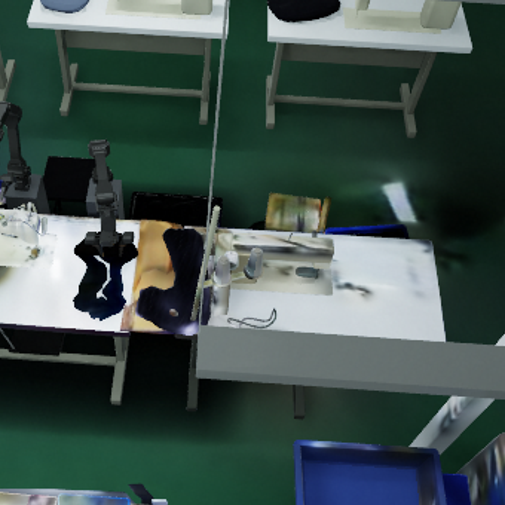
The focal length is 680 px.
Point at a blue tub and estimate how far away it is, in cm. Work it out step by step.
Location: (328, 468)
Opposite edges: (294, 484), (445, 494)
Apparent span = √((445 - 294)² + (494 - 484)²) = 151 px
Real span ≈ 49.7 cm
Distance = focal length × real span / apparent span = 680 × 49.7 / 151 = 223.8 cm
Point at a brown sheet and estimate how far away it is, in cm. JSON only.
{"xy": [159, 272], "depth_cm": 279.3}
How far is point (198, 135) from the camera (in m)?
4.259
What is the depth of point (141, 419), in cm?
323.0
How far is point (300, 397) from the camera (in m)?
3.253
